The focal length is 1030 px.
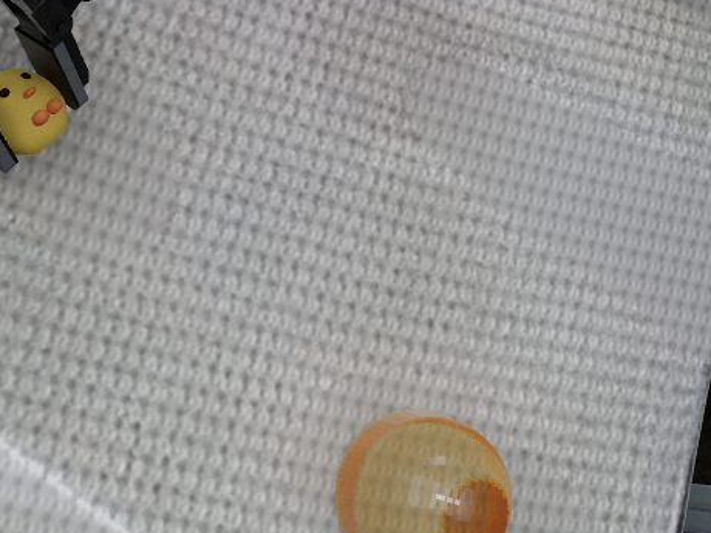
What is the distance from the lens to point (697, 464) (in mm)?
746

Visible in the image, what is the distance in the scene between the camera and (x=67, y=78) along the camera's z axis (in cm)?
40.6

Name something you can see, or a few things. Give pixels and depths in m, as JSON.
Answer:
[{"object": "orange translucent dome", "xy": [413, 487], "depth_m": 0.446}]

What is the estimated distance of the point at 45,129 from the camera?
1.335 feet

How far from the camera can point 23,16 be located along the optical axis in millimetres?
389
